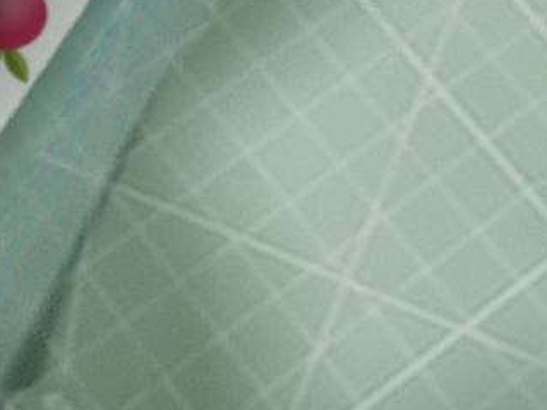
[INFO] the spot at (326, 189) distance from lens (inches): 9.6
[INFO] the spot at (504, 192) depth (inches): 9.7
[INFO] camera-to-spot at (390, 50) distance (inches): 9.9
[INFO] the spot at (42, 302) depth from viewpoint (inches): 9.1
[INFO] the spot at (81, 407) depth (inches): 9.0
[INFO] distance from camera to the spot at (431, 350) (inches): 9.3
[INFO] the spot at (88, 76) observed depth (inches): 9.7
